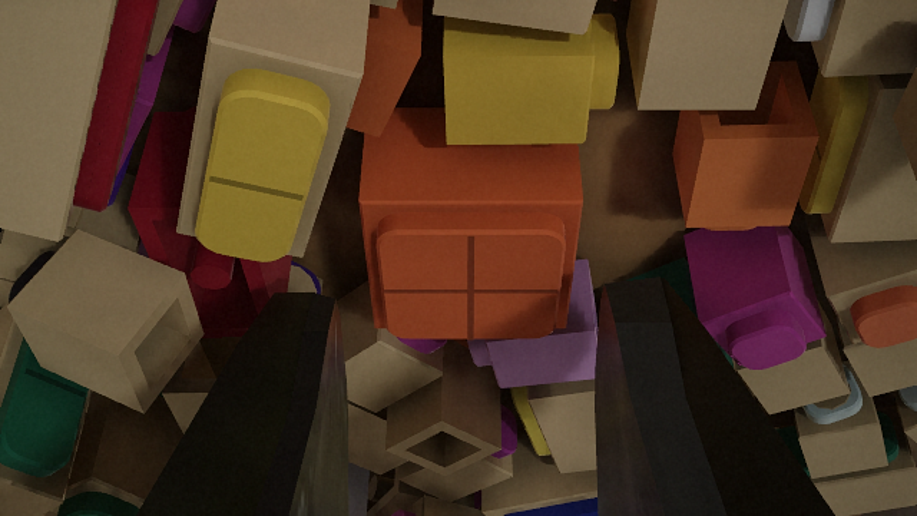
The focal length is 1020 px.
does the tool need to go right to center on the surface at (867, 287)
=> yep
Which way and how far, on each of its three axes, should the hand travel to reach the surface at (762, 313)? Tell me briefly.
=> Estimate: 2.3 centimetres to the right, 0.7 centimetres up and 0.6 centimetres forward.
What left-right and up-down translation of the end effector aligns it with the surface at (870, 465), leaving depth alone? Tell me briefly.
=> Jog 4.1 centimetres to the right and 2.1 centimetres down.
How far should the fingers shift up or down, in the wrist frame, to be in line with the surface at (867, 287)? Tell me briefly.
=> A correction of 0.9 centimetres up.
